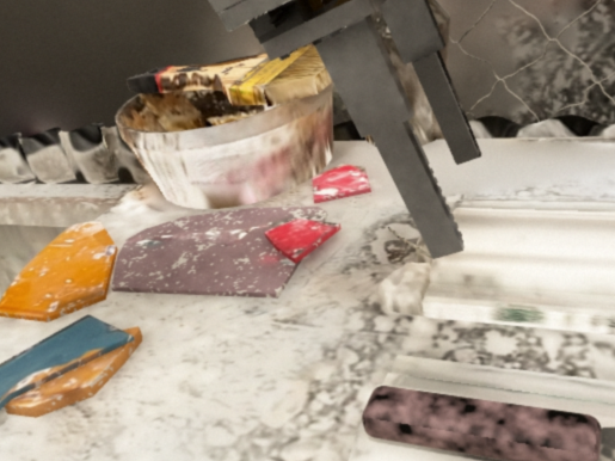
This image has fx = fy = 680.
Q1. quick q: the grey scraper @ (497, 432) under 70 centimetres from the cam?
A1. Yep.

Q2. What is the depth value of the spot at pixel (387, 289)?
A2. Roughly 42.2 centimetres.

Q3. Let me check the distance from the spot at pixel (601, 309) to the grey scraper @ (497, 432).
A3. Roughly 12.8 centimetres.

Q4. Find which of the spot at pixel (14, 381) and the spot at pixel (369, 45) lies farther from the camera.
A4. The spot at pixel (14, 381).

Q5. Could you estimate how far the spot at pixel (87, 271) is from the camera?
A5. Roughly 53.3 centimetres.

